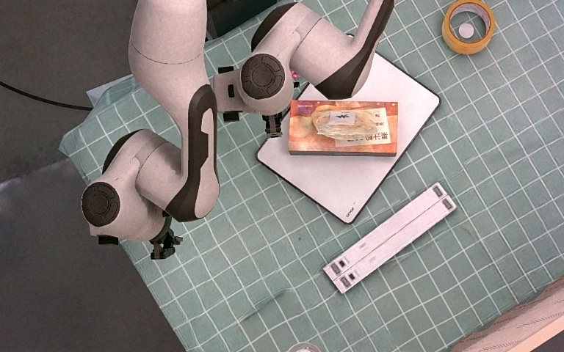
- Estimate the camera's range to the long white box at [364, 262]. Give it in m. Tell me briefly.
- 2.69 metres.
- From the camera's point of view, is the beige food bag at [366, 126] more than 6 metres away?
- no
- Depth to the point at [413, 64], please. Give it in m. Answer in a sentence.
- Its depth is about 2.76 metres.
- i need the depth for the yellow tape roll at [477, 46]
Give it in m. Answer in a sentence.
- I'd estimate 2.71 metres.
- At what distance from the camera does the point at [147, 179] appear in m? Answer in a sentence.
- It's 2.30 metres away.
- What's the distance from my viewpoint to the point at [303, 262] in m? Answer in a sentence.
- It's roughly 2.71 metres from the lens.
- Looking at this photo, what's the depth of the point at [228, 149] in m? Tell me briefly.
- Roughly 2.75 metres from the viewpoint.
